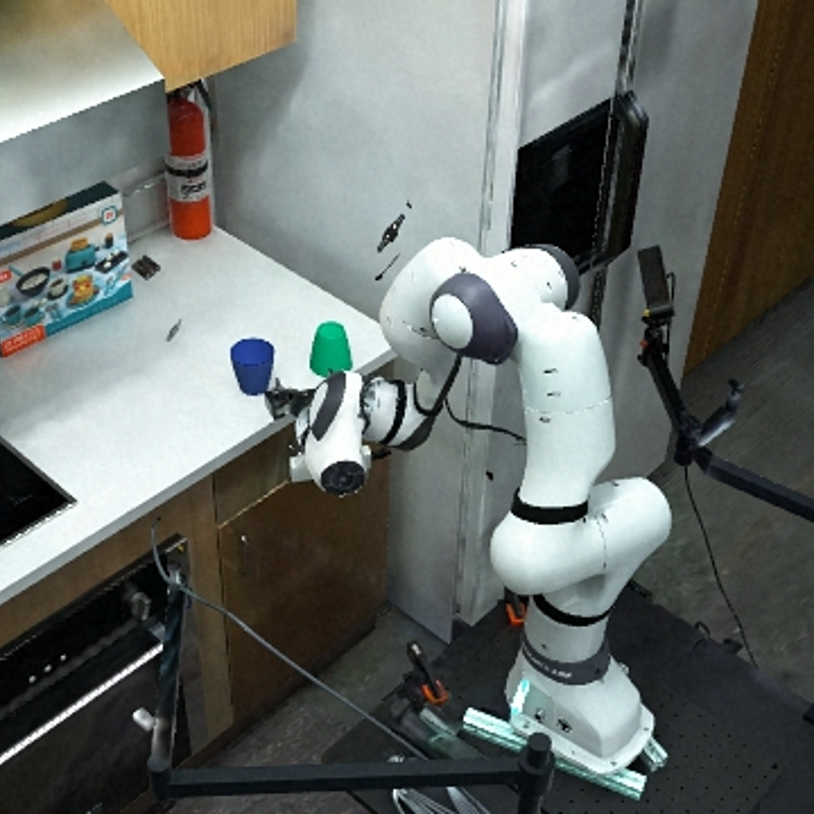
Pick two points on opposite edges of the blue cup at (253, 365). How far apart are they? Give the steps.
True span ~ 10.4 cm
Edge pixels: (253, 337), (253, 395)
Span in pixels = 395 - 337 = 58 px
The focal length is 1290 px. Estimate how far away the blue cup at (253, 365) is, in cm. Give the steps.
Depth = focal length * true span / span in pixels = 1290 * 10.4 / 58 = 231.3 cm
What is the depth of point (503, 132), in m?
2.102
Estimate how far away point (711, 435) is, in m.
1.945
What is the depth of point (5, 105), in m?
1.611
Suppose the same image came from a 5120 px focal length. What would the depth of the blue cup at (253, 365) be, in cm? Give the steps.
Depth = focal length * true span / span in pixels = 5120 * 10.4 / 58 = 918.1 cm
